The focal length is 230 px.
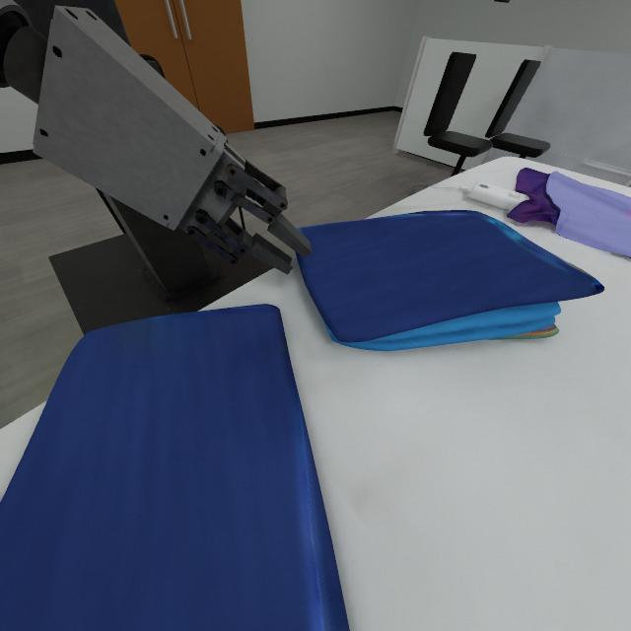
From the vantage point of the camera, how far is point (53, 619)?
134mm

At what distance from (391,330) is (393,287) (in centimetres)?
6.8

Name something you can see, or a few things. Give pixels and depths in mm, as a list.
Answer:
- white power bank (493,199): 561 mm

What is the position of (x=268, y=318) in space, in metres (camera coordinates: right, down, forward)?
(-0.059, 0.004, 0.290)

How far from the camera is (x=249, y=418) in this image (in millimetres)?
213

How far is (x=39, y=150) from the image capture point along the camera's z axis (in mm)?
160

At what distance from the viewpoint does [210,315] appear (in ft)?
0.944

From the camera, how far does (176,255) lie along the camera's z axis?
618 millimetres

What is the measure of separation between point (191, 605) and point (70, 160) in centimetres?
31.1

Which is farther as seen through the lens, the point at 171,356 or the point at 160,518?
the point at 171,356

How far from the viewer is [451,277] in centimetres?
30.0

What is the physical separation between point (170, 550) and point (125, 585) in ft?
0.085

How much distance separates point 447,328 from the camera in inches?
10.62

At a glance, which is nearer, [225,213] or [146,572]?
[146,572]

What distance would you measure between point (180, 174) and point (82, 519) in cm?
26.4

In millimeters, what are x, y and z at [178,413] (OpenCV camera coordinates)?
(-126, 90, 211)

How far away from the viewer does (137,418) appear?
206 mm
